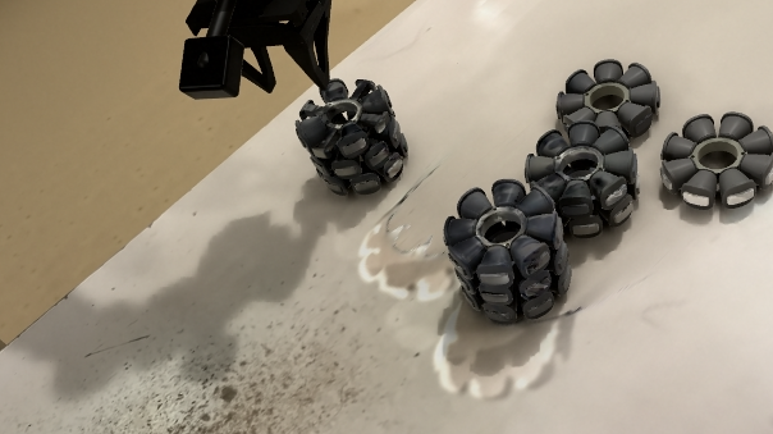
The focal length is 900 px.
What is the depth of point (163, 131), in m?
2.45
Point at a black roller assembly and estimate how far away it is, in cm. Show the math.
Position in the image: (495, 275)
Endpoints: (447, 255), (555, 211)
Size in the image = √((555 - 447)² + (255 - 211)²) = 117 px
Real size ≈ 8.7 cm
Depth = focal length · real size / size in the image = 900 · 8.7 / 117 = 66.9 cm
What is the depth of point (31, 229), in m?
2.38
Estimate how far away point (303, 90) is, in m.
2.35
